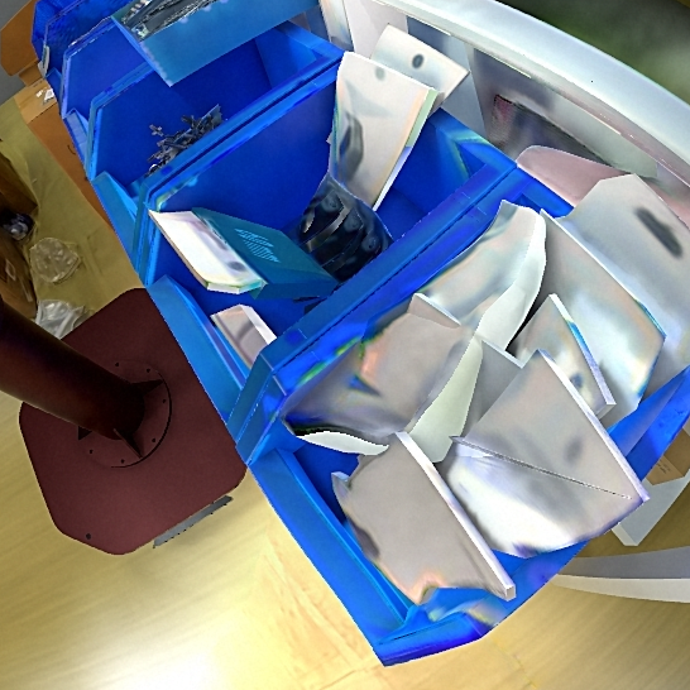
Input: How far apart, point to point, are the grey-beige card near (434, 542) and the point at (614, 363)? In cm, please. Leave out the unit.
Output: 8.6
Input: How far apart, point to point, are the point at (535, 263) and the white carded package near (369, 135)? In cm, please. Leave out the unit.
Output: 11.2
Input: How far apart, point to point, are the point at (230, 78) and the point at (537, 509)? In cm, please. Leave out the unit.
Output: 33.8
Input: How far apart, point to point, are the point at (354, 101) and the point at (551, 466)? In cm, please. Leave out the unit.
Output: 19.2
